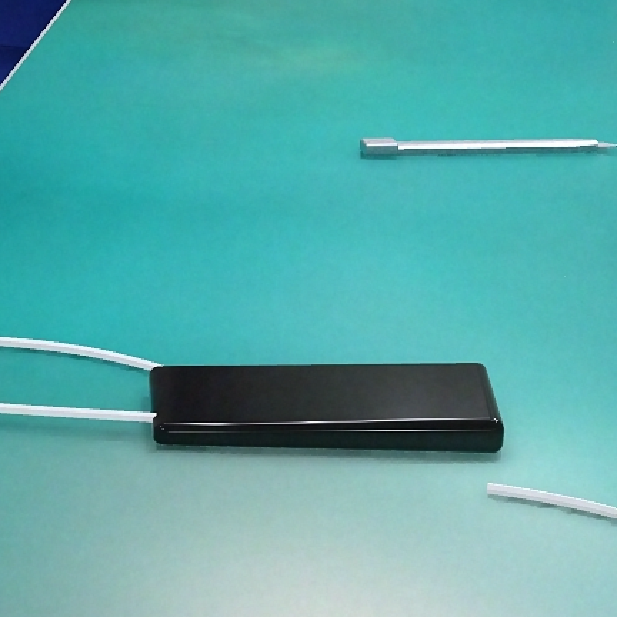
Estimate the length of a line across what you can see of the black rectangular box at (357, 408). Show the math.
Actual size ≈ 15.7 cm
Endpoints: (150, 408), (498, 408)
Size in the image = 498 - 150 = 348 px
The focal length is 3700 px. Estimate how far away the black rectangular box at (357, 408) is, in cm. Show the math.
Depth = focal length · actual size / size in the image = 3700 · 15.7 / 348 = 166.9 cm
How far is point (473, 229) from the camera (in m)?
1.99
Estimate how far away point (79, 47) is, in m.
2.33
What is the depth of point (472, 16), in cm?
243.6
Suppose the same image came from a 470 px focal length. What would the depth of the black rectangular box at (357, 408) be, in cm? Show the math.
Depth = focal length · actual size / size in the image = 470 · 15.7 / 348 = 21.2 cm
